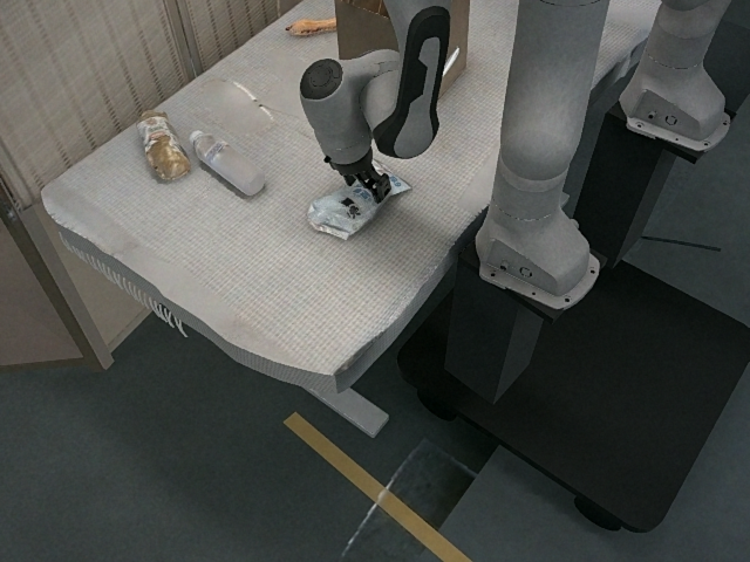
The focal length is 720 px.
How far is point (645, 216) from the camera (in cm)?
176.4
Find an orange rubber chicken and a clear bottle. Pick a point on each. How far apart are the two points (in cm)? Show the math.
Orange rubber chicken: pixel (297, 29), depth ~ 168.2 cm
Clear bottle: pixel (236, 165), depth ~ 138.2 cm
Gap in the image plane ~ 37.3 cm
Depth gap = 168.2 - 138.2 = 30.0 cm
Total distance = sqrt(gap in the image plane**2 + depth gap**2) = sqrt(37.3**2 + 30.0**2) = 47.9 cm
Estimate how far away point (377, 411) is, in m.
1.89
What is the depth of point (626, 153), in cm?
156.2
